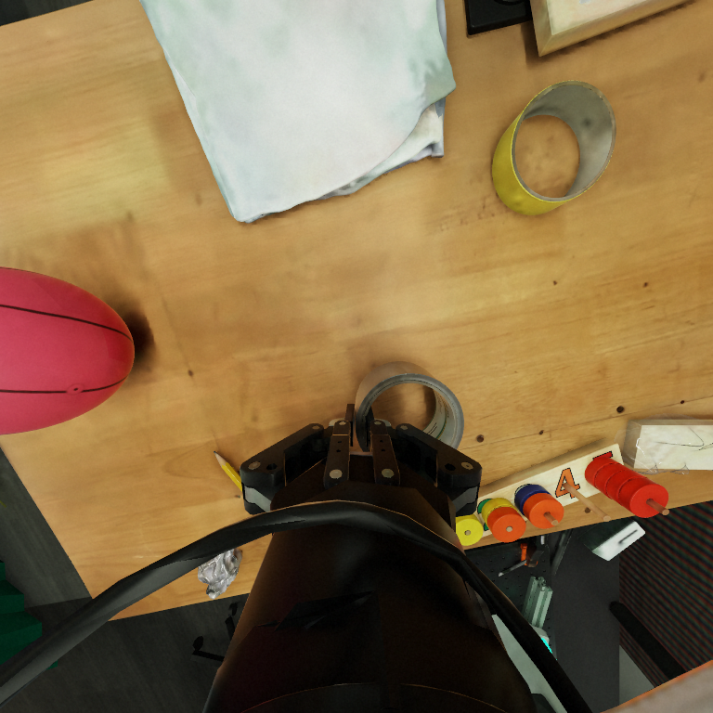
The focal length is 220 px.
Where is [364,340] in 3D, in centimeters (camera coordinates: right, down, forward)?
(0.8, -1.7, 22.9)

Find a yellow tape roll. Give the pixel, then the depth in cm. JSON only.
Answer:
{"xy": [581, 97], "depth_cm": 17.5}

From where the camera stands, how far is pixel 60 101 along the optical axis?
0.612ft

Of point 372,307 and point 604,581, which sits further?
point 604,581

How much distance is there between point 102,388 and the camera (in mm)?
174

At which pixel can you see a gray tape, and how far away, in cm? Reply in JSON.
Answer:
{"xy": [380, 378], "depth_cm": 18.6}

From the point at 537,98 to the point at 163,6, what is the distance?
0.926 ft

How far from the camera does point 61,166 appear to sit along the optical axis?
19.5 centimetres

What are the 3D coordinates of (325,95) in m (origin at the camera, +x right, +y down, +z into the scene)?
(-0.024, -0.204, 0.174)

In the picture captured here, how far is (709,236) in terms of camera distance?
0.706ft

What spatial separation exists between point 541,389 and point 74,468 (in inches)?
20.71

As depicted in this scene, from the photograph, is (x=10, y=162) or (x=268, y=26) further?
(x=10, y=162)

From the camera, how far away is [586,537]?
430 millimetres

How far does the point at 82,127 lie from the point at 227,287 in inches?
6.70

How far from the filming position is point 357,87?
0.561 ft

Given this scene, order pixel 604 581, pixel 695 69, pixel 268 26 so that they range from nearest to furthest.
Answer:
pixel 268 26, pixel 695 69, pixel 604 581

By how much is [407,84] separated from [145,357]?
33.4 cm

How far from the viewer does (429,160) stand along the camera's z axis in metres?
0.199

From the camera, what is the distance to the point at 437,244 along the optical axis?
21.3cm
